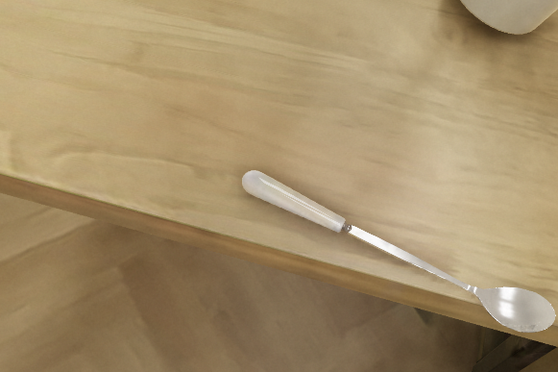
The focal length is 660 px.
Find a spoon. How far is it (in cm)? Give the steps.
Pixel: (535, 317)
Endpoints: (244, 188), (552, 323)
Apparent size = sqrt((552 - 244)^2 + (323 - 188)^2) = 336 px
Actual size ≈ 17.3 cm
Depth = focal length * actual size / apparent size = 660 * 17.3 / 336 = 34.0 cm
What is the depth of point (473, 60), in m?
0.416
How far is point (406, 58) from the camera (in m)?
0.415
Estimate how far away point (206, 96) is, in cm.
39.7
